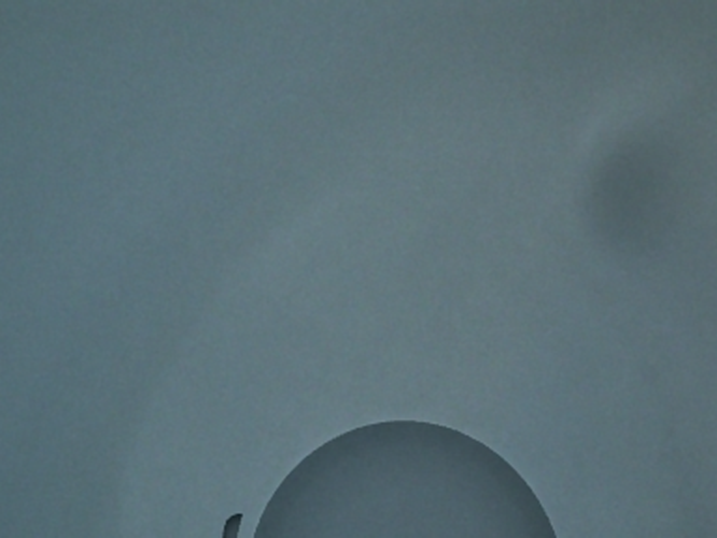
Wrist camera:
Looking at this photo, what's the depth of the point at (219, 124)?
Roughly 8.2 centimeters.
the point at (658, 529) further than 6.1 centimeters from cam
Yes
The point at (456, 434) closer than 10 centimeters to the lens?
No
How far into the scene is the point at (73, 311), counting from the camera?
Maybe 7.5 centimeters.
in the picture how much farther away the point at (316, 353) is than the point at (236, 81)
The gap is 3.7 centimeters.
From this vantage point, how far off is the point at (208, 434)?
It's about 10.0 centimeters away.
